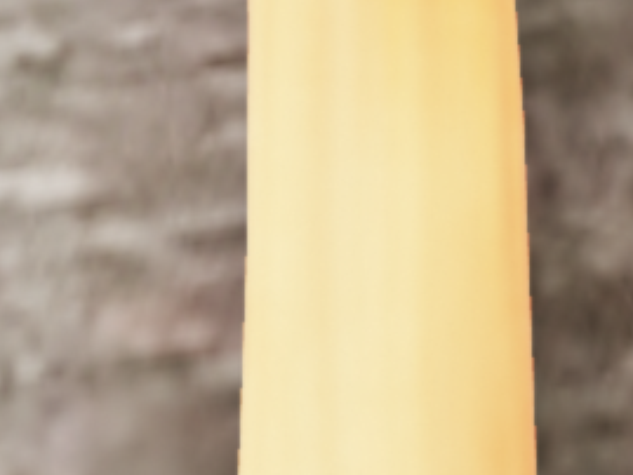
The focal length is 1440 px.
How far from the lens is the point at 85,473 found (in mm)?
119

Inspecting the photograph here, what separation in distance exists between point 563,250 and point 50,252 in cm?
4.4

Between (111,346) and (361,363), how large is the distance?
0.05m

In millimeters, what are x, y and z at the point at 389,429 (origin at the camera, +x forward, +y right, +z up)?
(76, 4, -10)

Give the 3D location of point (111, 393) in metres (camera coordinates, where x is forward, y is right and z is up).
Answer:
(0.122, -0.017, -0.013)

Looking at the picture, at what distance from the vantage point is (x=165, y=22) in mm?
136

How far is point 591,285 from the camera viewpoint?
0.12 metres

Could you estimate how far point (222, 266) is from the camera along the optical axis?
4.94 inches

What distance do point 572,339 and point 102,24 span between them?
0.05m

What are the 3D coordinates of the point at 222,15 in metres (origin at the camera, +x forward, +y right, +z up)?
(0.135, -0.009, 0.020)

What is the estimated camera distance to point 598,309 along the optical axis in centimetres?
12.1

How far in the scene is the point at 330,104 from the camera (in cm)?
8.5

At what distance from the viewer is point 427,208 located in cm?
8.1

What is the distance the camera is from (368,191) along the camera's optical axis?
3.22 inches

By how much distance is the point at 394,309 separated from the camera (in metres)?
0.08
